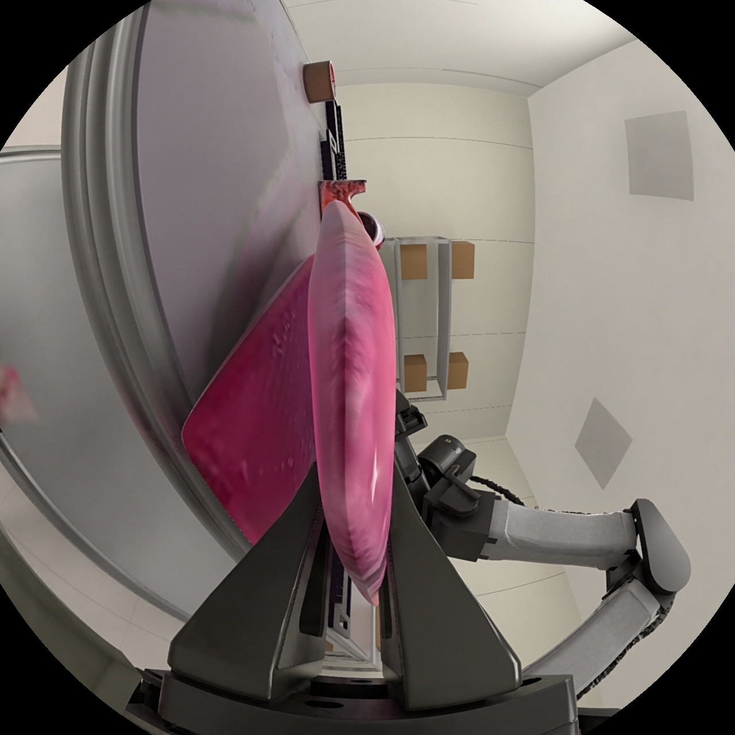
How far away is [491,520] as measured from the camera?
0.255 meters

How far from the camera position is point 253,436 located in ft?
0.519

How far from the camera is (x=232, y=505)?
138 millimetres

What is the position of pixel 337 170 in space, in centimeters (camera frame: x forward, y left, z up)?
(64.5, 7.9, 51.5)

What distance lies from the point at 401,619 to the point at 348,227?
14.4 centimetres

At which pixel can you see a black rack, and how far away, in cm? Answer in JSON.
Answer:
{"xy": [329, 147], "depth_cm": 51.8}

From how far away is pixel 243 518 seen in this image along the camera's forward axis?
0.146 metres

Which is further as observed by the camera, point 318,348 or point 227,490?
point 227,490

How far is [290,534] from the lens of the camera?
56 mm

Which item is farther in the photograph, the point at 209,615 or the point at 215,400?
the point at 215,400

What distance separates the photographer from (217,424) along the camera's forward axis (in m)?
0.129

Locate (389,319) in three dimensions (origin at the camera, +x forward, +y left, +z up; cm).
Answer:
(8.2, -0.6, 1.4)

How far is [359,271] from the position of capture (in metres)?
0.083

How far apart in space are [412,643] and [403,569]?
0.017m

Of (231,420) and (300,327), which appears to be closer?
(231,420)

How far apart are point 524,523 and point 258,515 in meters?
0.259

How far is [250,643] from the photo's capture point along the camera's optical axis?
2.9 cm

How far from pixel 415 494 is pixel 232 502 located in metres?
0.227

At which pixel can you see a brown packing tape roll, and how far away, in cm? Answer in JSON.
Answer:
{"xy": [320, 75], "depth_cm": 33.0}
